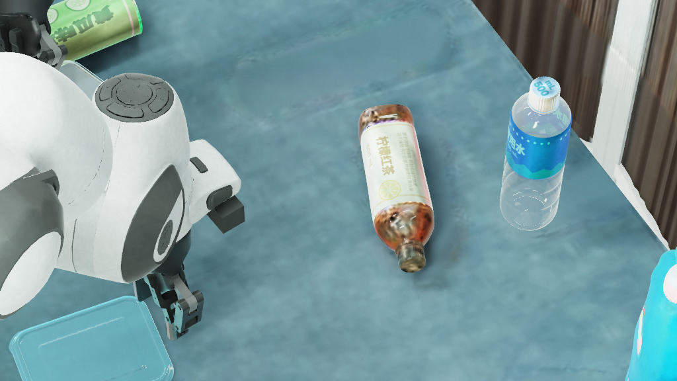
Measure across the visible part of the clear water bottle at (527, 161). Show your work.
Physical size ≈ 6.1 cm
Endpoints: (505, 158), (564, 166)
Size in the image = √((564 - 505)² + (166 - 158)²) = 60 px
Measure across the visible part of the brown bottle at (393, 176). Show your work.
Physical size ≈ 6.2 cm
Endpoints: (367, 182), (424, 170)
Size in the image = √((424 - 367)² + (182 - 170)²) = 58 px
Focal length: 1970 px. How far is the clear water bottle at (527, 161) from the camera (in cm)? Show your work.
Distance from the camera = focal length · physical size / size in the image = 1970 · 6.1 / 60 = 200.3 cm
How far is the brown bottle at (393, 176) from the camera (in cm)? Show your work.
Distance from the camera = focal length · physical size / size in the image = 1970 · 6.2 / 58 = 210.6 cm
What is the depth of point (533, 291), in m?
2.06
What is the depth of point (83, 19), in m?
2.20
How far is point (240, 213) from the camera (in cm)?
187.7
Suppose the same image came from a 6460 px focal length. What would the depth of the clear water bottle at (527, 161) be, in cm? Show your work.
Distance from the camera = focal length · physical size / size in the image = 6460 · 6.1 / 60 = 656.8 cm
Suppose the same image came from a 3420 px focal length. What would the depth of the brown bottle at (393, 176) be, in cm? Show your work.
Distance from the camera = focal length · physical size / size in the image = 3420 · 6.2 / 58 = 365.6 cm
